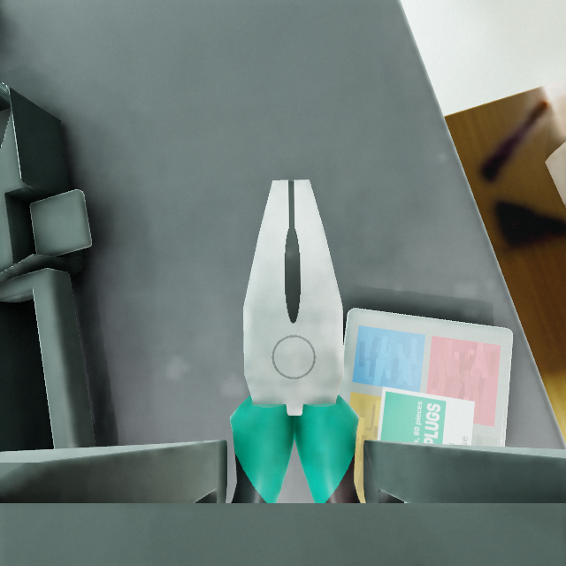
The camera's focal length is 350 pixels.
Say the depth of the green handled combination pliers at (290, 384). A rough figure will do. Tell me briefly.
It's about 3 inches away.
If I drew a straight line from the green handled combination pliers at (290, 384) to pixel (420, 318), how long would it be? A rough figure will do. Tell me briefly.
Around 4 inches, point to point.
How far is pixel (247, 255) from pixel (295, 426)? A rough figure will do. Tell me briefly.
approx 5 inches
